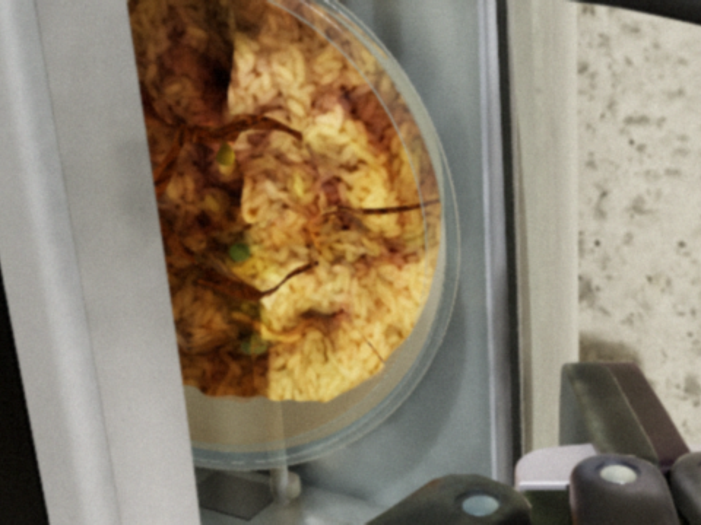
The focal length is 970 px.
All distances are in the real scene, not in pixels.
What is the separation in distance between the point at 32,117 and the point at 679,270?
24.1cm

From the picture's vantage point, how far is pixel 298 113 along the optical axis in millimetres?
292

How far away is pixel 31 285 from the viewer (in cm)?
19.7

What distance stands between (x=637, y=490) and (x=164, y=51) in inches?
8.71

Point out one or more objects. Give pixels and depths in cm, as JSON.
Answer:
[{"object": "clear bowl", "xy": [212, 430], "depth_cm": 32.1}]

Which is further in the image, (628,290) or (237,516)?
(237,516)

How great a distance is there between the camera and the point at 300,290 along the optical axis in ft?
1.043

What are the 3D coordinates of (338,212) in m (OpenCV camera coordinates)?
(-0.004, -0.016, 0.304)

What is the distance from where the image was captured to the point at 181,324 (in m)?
0.321

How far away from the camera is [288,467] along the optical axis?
0.412m

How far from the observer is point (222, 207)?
310 mm

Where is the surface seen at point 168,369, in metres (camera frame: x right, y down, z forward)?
(-0.040, 0.024, 0.217)

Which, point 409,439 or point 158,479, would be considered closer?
point 158,479

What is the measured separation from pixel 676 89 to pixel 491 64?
0.070 m

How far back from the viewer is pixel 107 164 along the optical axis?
0.199 meters

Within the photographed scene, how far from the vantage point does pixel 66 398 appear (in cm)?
20.2

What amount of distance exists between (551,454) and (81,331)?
105mm

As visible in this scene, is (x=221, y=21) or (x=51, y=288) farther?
(x=221, y=21)
